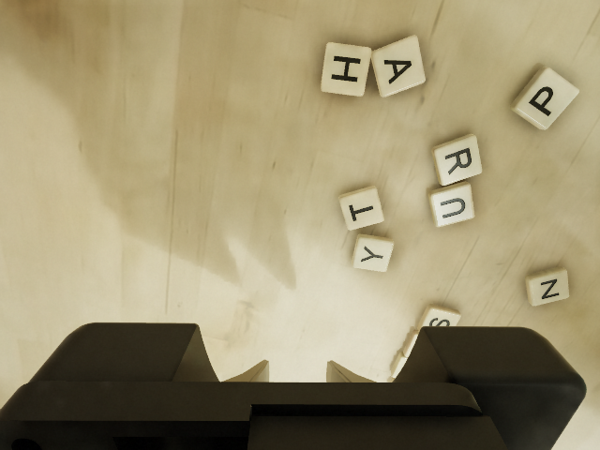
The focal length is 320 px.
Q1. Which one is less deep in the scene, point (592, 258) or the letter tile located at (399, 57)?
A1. letter tile located at (399, 57)

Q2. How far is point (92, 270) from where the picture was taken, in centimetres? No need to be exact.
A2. 19

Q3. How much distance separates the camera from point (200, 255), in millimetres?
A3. 184

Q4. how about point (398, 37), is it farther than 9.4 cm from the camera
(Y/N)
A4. Y

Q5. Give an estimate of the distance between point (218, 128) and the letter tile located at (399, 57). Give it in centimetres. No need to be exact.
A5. 9

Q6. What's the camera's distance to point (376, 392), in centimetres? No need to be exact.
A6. 4

